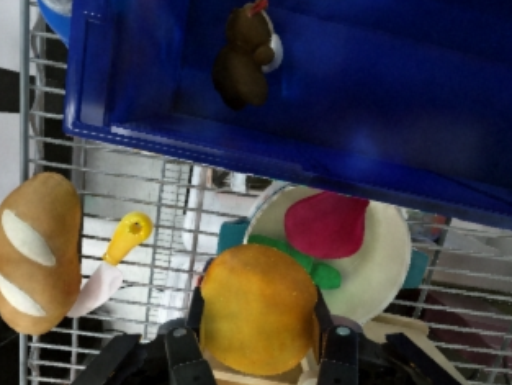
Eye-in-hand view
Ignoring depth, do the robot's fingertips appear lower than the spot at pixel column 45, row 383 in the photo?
no
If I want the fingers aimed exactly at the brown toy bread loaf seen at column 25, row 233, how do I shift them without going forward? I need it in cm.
16.4 centimeters left, 1.6 centimeters up
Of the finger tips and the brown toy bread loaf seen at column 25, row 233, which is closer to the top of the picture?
the brown toy bread loaf seen at column 25, row 233
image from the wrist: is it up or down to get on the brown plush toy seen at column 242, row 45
up
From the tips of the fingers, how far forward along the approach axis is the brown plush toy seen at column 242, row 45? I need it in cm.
8.9 centimeters
